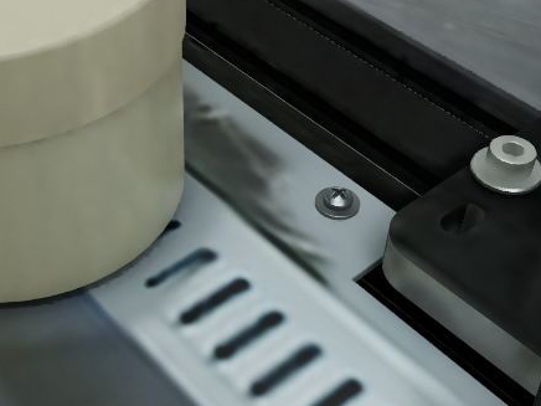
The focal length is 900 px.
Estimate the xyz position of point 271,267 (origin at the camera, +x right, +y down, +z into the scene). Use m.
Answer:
(0.000, 0.014, 0.197)

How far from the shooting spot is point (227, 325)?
7.27 inches

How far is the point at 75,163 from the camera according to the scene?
16.4cm

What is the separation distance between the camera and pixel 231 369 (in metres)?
0.177

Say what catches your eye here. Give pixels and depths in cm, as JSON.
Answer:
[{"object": "beige round container", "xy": [124, 175], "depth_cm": 17.5}]

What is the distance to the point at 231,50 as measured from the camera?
273 mm

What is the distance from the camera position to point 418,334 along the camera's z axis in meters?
0.186

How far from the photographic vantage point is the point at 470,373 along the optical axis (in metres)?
0.183

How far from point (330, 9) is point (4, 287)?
0.145 meters

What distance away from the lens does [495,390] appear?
0.181 m

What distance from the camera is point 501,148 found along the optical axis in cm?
19.8

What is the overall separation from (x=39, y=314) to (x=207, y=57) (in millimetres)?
103

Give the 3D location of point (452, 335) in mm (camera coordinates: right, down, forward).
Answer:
(39, 29, 200)
